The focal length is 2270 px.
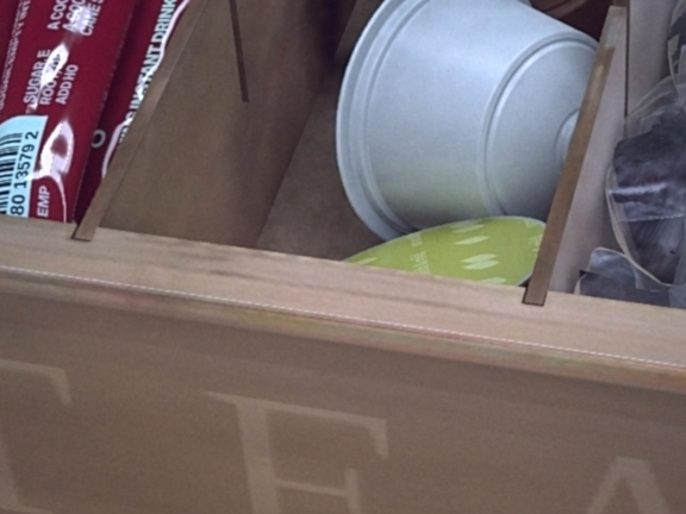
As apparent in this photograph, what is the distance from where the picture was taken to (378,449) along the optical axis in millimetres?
346

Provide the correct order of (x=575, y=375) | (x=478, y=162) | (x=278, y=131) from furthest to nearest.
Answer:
(x=278, y=131), (x=478, y=162), (x=575, y=375)

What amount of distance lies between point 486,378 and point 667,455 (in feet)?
0.094

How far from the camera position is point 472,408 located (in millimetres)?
333

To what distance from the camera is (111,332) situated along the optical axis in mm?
343

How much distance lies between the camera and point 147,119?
362 millimetres

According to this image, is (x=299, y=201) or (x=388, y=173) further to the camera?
(x=299, y=201)

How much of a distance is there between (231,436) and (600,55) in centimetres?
8.5

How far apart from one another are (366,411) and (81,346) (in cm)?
4.5

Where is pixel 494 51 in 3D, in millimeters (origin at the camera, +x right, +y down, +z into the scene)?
(26, -35, 390)

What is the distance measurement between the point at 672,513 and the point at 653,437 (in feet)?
0.056

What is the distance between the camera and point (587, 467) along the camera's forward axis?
33.6 cm

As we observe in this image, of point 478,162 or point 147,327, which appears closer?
point 147,327

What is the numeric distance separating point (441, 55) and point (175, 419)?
0.278 feet

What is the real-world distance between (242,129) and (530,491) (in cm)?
10.3

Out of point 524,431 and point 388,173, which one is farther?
point 388,173

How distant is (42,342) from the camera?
1.144 feet

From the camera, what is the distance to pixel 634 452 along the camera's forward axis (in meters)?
0.331

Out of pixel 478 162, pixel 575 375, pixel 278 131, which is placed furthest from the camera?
pixel 278 131

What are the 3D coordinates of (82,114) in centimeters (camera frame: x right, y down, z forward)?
(-4.5, -2.5, 39.2)

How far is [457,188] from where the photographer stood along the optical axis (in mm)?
393

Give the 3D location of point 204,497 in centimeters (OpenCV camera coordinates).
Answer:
(-2.2, 3.9, 36.6)

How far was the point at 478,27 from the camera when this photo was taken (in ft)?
1.298
